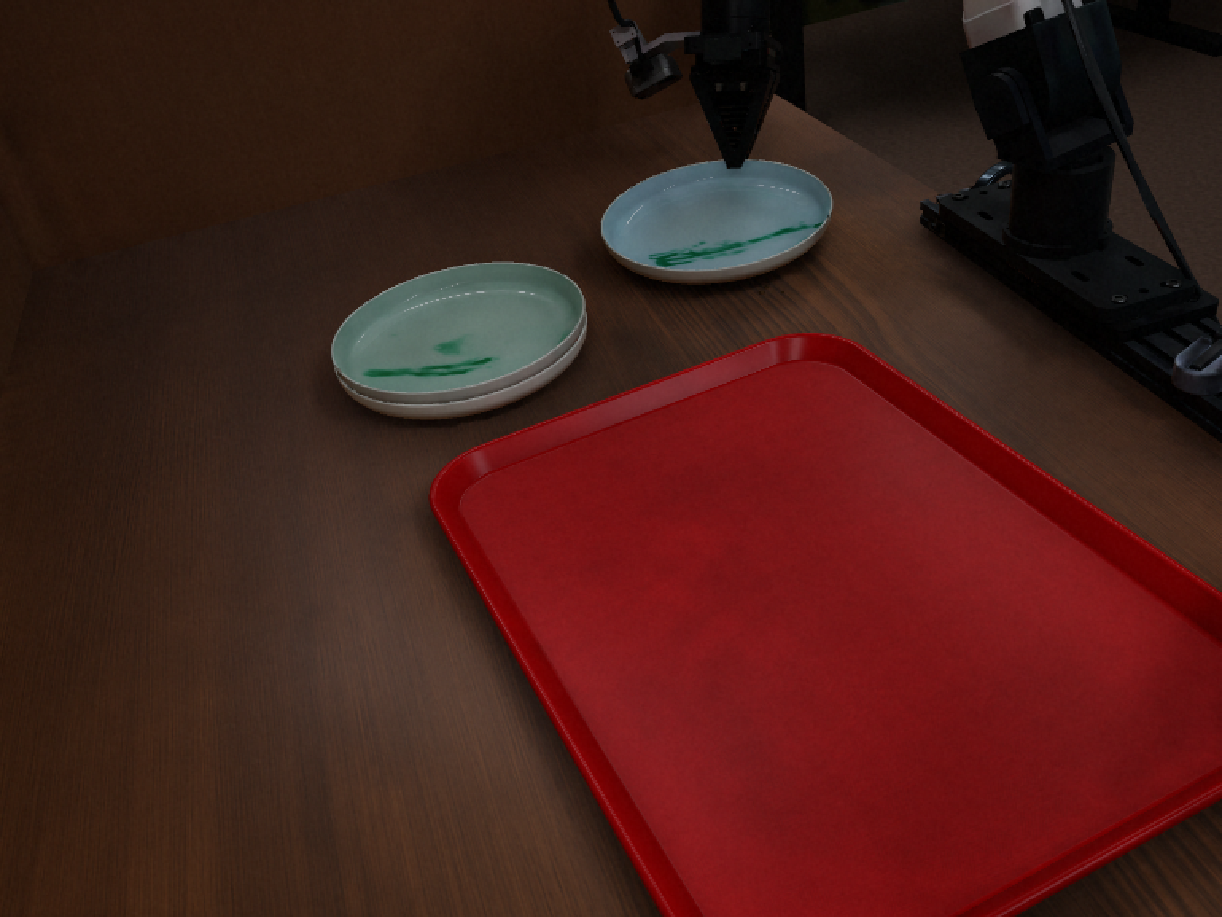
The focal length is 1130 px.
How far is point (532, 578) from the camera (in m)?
0.620
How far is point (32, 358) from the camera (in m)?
0.940
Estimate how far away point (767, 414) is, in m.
0.718
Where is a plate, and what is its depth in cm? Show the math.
Position in the image: (750, 206)
Opposite edges: (600, 227), (830, 216)
Size in the image = sqrt((830 - 600)**2 + (227 - 216)**2) = 230 px
Physical size ~ 18.4 cm
Depth = focal length * physical size / size in the image = 1130 * 18.4 / 230 = 90.4 cm
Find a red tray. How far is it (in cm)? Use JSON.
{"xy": [751, 581], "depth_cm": 59.4}
